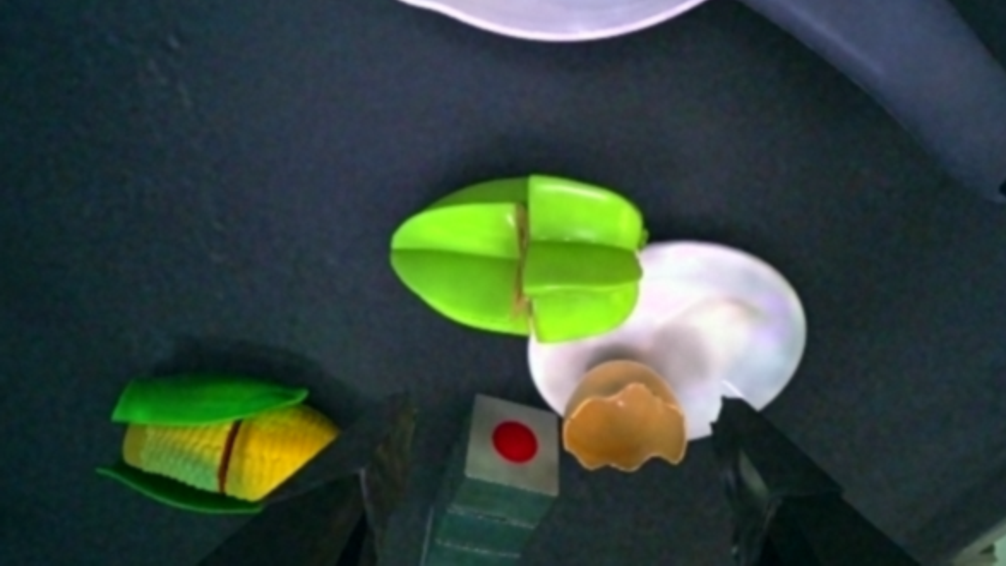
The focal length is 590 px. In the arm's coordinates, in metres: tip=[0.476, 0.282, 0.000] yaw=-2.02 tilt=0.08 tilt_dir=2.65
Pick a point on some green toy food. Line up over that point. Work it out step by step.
Green toy food: at (564, 242)
Spot straight below the gripper: (559, 295)
Gap right in the image ≈ 0.001 m
Gap up in the image ≈ 0.014 m
Image right, in the arm's axes = (cos(yaw), sin(yaw)) = (cos(-2.02), sin(-2.02)) = (-0.434, -0.901)
Image up, in the arm's axes = (-sin(yaw), cos(yaw)) = (0.901, -0.434)
Move = gap right · image right + gap up · image up = 0.001 · (-0.434, -0.901) + 0.014 · (0.901, -0.434) = (0.012, -0.007) m
Target = tip + move = (0.476, 0.282) + (0.012, -0.007) = (0.488, 0.275) m
Distance to move = √(0.012² + (-0.007)²) = 0.014 m
Lined up already (within 0.02 m)? 0.014 < 0.02, so yes
